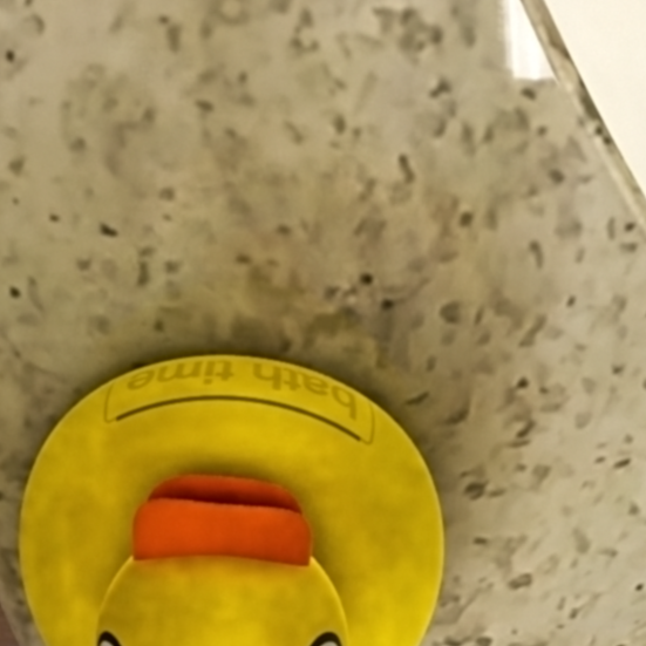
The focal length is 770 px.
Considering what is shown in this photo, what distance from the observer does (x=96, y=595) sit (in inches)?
4.37

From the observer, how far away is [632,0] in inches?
7.85

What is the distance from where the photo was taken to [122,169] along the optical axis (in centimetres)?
11.4

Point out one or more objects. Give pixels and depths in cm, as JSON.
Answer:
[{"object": "yellow duck", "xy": [230, 612], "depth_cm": 8.1}]

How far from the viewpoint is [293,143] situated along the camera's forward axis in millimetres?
114

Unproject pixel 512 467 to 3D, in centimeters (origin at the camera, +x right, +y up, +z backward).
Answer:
(3.6, -2.8, -14.2)

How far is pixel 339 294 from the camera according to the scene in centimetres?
12.5

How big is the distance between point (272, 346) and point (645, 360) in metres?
0.07

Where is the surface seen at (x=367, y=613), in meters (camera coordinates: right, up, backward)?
(0.007, -0.046, -0.115)

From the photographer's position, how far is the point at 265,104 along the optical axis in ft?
0.36

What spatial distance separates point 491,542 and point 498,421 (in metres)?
0.03

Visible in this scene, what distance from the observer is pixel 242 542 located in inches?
3.39

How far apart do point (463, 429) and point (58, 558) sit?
73mm

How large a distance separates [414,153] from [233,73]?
0.03 m

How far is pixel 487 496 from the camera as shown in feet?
0.47
